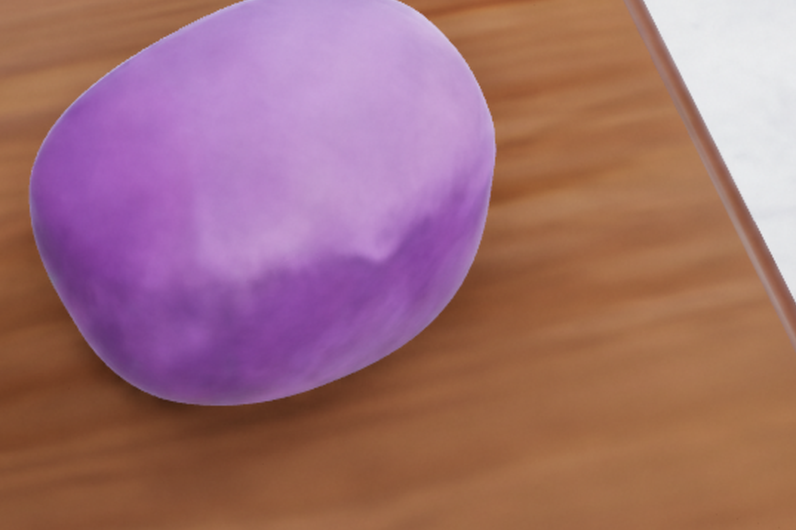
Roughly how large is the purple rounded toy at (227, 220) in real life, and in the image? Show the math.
Real size ≈ 6.3 cm
Endpoints: (62, 303), (482, 93)
Apparent size = √((482 - 62)² + (303 - 93)²) = 470 px
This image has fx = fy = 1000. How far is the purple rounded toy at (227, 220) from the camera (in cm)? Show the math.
Distance = focal length · real size / apparent size = 1000 · 6.3 / 470 = 13.4 cm
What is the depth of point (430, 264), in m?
0.132
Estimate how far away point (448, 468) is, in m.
0.159
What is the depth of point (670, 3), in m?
1.097
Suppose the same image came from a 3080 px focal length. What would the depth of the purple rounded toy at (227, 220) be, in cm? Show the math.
Distance = focal length · real size / apparent size = 3080 · 6.3 / 470 = 41.3 cm
